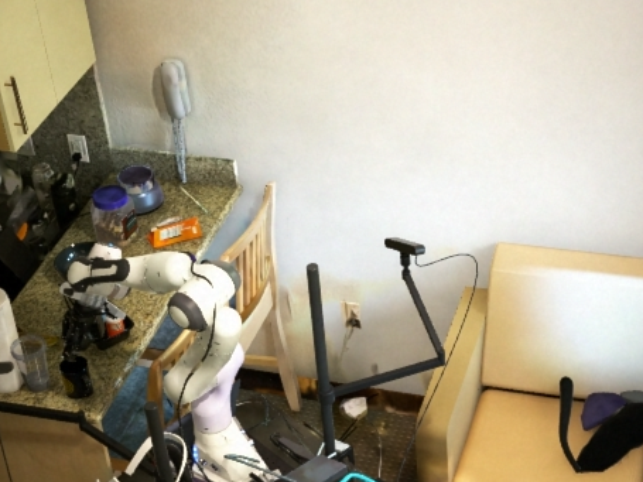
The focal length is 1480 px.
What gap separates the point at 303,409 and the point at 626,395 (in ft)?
4.510

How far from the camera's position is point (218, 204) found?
16.636 feet

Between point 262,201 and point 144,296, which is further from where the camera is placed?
point 262,201

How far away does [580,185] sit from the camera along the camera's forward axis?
4.717 meters

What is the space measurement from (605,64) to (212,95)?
1330 mm

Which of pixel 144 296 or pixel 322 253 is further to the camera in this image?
pixel 322 253

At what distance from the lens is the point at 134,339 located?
4.515 meters

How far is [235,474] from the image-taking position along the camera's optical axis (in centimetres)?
419.2

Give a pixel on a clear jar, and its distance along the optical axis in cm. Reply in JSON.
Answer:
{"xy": [122, 222], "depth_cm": 485.5}

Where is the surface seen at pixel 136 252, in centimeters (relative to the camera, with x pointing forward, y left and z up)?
(488.3, 60.7, -3.7)

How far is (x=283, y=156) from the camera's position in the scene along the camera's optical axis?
16.491 feet

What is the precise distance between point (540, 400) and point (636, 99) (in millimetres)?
1068

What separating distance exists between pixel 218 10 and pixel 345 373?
151.6 centimetres

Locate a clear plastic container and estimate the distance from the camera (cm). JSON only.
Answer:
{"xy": [38, 380], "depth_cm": 432.2}

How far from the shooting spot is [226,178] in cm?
513.8

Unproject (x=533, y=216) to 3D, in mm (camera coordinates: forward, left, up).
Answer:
(4846, -696, 79)

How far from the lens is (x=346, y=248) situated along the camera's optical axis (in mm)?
5176

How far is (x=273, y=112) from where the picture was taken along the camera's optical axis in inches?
194.16

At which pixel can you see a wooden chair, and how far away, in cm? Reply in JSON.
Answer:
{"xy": [264, 279], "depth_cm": 510.2}

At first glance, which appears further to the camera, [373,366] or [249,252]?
[373,366]

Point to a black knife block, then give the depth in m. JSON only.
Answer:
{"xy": [16, 265], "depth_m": 4.857}

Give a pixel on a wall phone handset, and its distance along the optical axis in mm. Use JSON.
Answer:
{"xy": [178, 81], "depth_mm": 4947}
